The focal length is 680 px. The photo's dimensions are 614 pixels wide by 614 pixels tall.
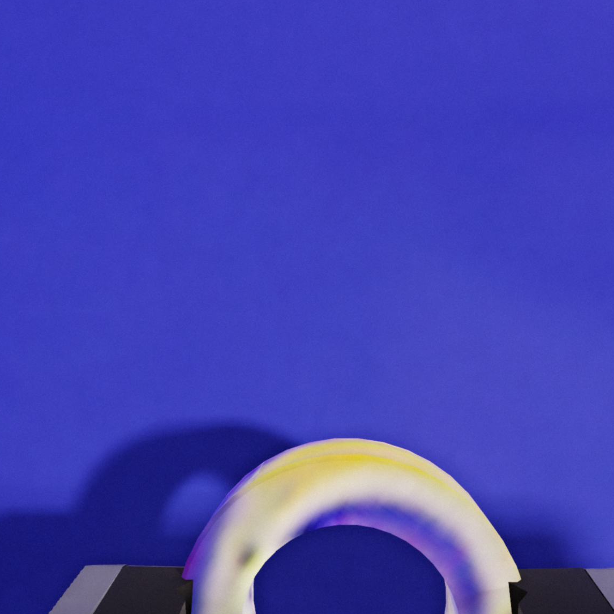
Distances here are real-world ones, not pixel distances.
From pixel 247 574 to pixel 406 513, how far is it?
0.065 feet

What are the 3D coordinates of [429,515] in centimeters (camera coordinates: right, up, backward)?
(1.4, -2.4, -7.8)

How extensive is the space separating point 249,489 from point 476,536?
2.7 cm

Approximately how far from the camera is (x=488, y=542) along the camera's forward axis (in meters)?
0.078

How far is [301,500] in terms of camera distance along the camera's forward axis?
7.9 centimetres

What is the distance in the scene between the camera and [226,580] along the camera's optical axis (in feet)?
0.261

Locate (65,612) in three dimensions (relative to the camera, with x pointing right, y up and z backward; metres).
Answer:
(-0.026, -0.033, -0.073)

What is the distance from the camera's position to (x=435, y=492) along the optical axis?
0.078 metres

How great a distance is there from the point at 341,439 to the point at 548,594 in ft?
0.097

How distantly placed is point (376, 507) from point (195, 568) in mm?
23

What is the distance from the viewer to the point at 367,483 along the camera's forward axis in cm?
7.9

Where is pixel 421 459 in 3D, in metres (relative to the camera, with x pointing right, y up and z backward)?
(0.015, -0.020, -0.088)

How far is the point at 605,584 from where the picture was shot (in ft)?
0.251

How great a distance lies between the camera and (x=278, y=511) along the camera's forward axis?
79mm

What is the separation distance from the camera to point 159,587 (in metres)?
0.078

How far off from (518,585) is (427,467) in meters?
0.016

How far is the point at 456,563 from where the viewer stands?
0.256ft
